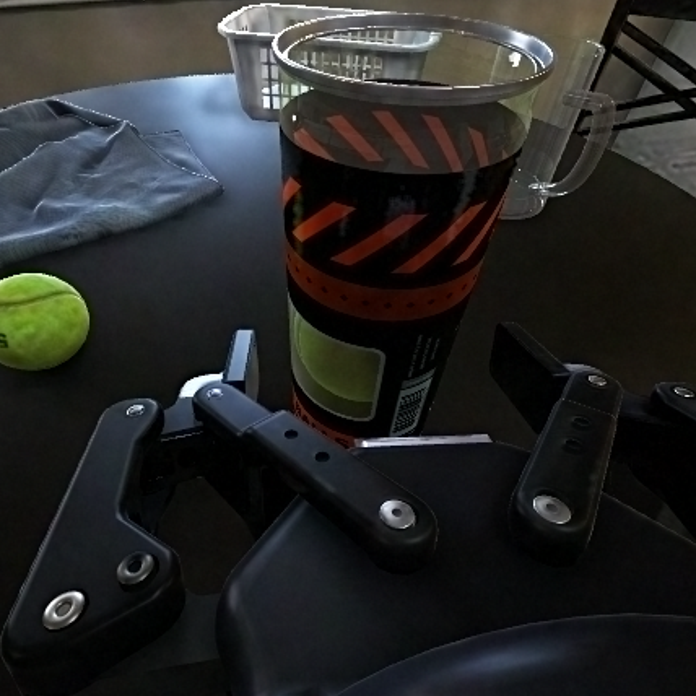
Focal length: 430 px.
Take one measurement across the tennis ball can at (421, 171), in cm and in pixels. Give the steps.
Physical size ≈ 14.5 cm
Edges: (412, 13), (435, 396)
Apparent size = sqrt((435 - 412)^2 + (396 - 13)^2) = 384 px
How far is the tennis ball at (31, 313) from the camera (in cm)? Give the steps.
Physical size ≈ 6.4 cm
Edges: (31, 273), (31, 370)
Apparent size = 370 - 273 = 97 px
Distance = focal length * physical size / apparent size = 430 * 6.4 / 97 = 28.4 cm
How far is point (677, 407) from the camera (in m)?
0.103
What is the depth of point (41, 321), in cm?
27.3
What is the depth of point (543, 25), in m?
1.312
